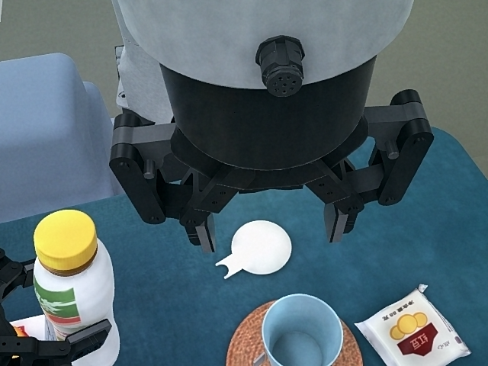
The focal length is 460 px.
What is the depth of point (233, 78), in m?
0.116
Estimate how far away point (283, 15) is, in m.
0.100
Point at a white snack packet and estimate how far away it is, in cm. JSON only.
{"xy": [416, 334], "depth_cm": 52.2}
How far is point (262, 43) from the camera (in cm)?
10.5
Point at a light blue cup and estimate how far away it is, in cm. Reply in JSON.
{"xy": [303, 341], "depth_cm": 54.1}
